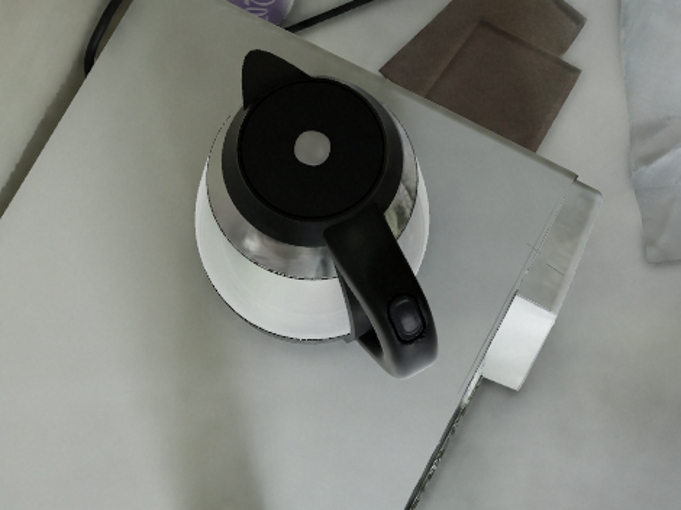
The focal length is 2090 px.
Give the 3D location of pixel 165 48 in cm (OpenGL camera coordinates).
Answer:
(-12.9, 15.2, -154.2)

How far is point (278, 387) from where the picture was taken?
1.475m

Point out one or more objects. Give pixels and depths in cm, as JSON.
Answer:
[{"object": "glass electric kettle", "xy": [313, 165], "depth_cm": 128.1}]

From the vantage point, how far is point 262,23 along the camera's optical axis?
1.549m

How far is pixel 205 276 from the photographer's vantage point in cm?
149.6

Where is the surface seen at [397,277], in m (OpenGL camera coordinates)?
(0.035, -0.014, -1.284)

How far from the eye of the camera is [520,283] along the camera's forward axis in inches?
59.01

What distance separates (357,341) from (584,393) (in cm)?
40.4

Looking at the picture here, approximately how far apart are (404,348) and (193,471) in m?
0.230

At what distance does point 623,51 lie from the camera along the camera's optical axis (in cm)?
187.4

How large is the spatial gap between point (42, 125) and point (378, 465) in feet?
1.167

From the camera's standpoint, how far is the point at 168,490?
1.455m

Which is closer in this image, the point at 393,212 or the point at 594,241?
the point at 393,212

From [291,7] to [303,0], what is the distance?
1.3 centimetres

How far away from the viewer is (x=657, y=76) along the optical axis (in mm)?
1856

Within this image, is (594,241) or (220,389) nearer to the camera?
(220,389)

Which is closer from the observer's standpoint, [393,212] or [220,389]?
[393,212]

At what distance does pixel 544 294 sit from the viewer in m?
1.496
